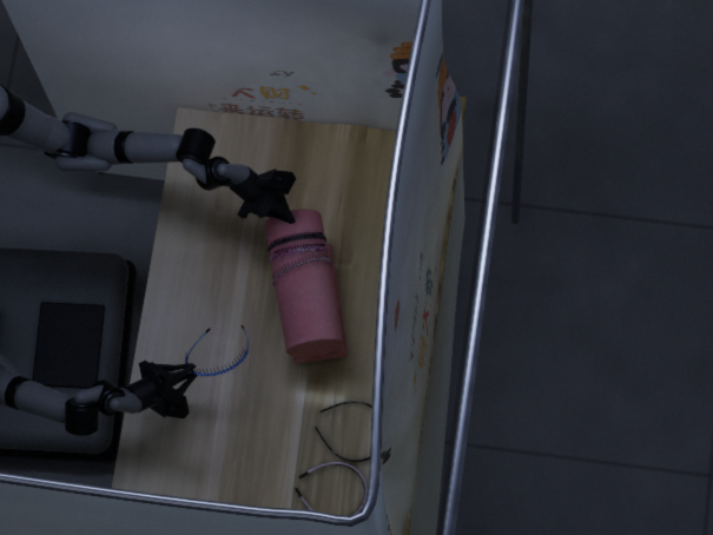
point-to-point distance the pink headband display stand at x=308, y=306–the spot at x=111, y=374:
0.93 m.
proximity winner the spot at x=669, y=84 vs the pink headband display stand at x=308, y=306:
The pink headband display stand at x=308, y=306.
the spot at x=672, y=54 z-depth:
5.62 m.
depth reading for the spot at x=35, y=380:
5.25 m.
